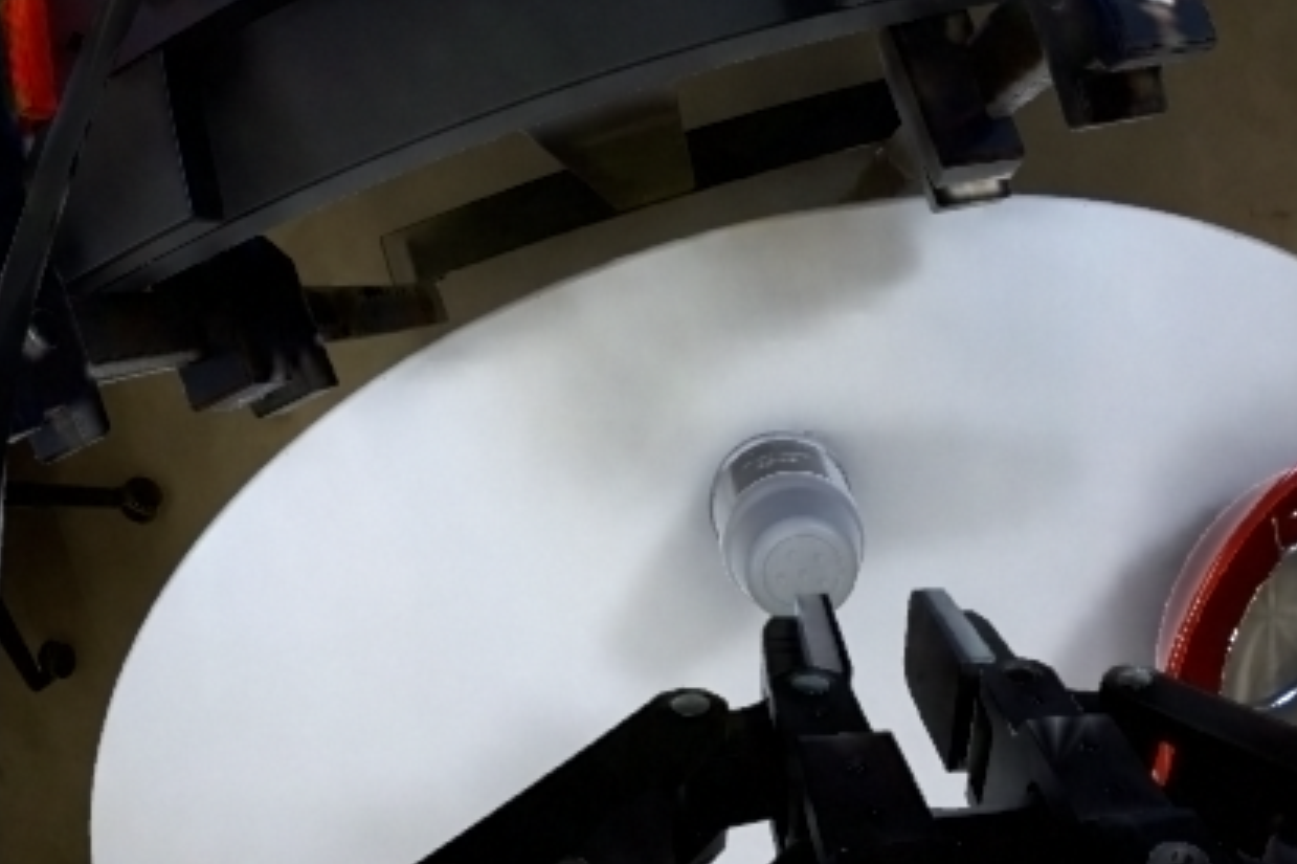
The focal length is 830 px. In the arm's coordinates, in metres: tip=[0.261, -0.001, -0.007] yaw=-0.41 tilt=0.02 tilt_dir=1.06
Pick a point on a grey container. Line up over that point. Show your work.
Grey container: at (774, 485)
Spot straight below the gripper: (839, 578)
Error right in the picture ≈ -0.015 m
Error up in the picture ≈ 0.020 m
Picture right, in the arm's axes = (cos(yaw), sin(yaw)) = (cos(-0.41), sin(-0.41)) = (0.917, -0.399)
Picture up, in the arm's axes = (-sin(yaw), cos(yaw)) = (0.399, 0.917)
Move = error right * picture right + error up * picture up = -0.015 * (0.917, -0.399) + 0.020 * (0.399, 0.917) = (-0.006, 0.024) m
New position = tip + move = (0.261, -0.001) + (-0.006, 0.024) = (0.255, 0.023) m
Distance to move = sqrt((-0.006)^2 + 0.024^2) = 0.025 m
Lined up before moving (within 0.02 m)? 0.025 >= 0.02, so no
